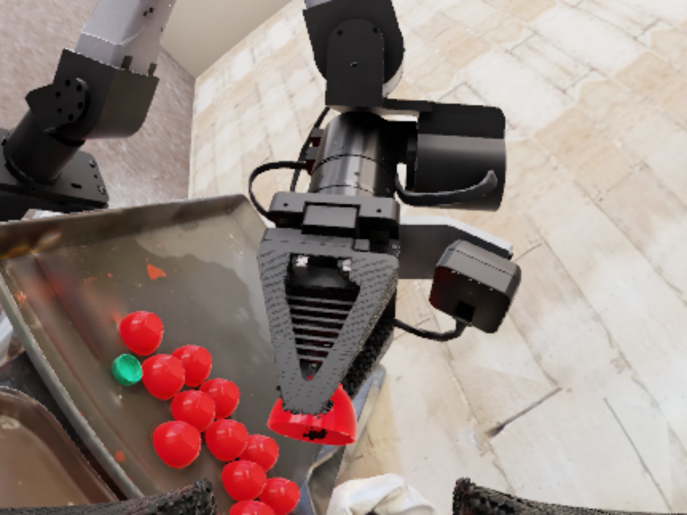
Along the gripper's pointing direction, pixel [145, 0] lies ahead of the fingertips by seventeen centimetres.
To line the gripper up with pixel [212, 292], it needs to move sixteen centimetres to the left.
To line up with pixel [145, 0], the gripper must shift left.
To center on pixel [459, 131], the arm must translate right.
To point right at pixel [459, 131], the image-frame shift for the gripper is up.
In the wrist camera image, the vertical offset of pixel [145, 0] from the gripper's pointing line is twenty-five centimetres up.
